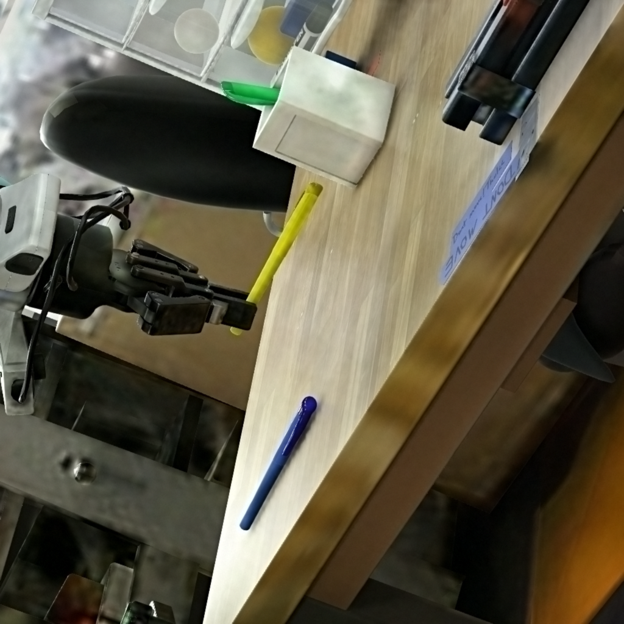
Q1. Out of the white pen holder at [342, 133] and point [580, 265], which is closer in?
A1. Point [580, 265].

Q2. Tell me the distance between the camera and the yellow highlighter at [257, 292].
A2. 1.89m.

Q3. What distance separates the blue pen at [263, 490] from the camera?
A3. 1.91m.

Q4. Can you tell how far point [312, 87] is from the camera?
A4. 2.01m.

